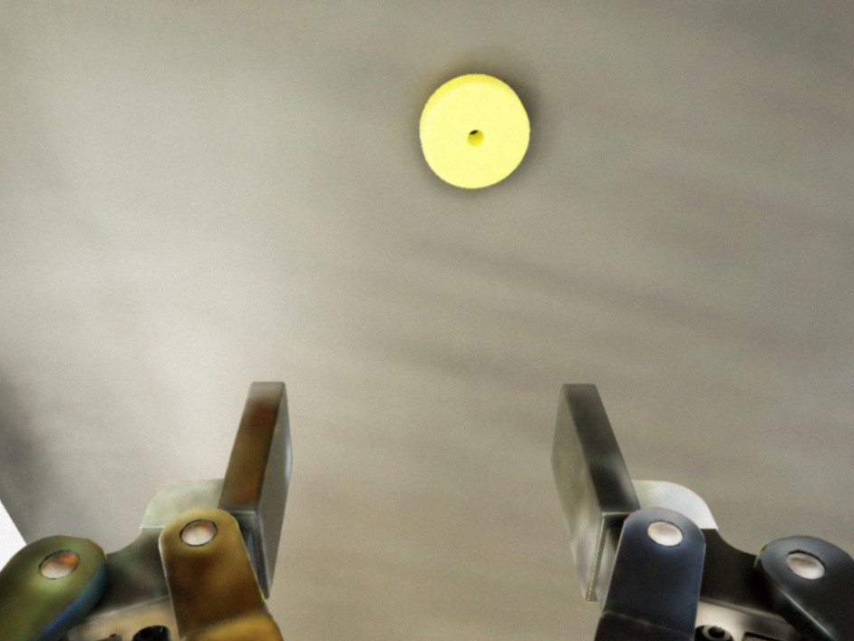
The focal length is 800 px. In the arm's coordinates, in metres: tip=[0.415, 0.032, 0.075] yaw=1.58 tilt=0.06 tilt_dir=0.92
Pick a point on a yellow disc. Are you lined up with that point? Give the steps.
Yellow disc: pixel (458, 158)
Going straight down, the gripper lands at: (394, 180)
Error right in the image ≈ 0.020 m
Error up in the image ≈ 0.012 m
Image right, in the arm's axes = (cos(yaw), sin(yaw)) = (cos(1.58), sin(1.58)) = (-0.009, 1.000)
Image up, in the arm's axes = (-sin(yaw), cos(yaw)) = (-1.000, -0.009)
Move = error right · image right + error up · image up = 0.020 · (-0.009, 1.000) + 0.012 · (-1.000, -0.009) = (-0.012, 0.020) m
Target = tip + move = (0.415, 0.032) + (-0.012, 0.020) = (0.403, 0.052) m
Distance to move = √((-0.012)² + 0.020²) = 0.023 m
Lined up (within 0.02 m)? 0.023 ≥ 0.02, so no
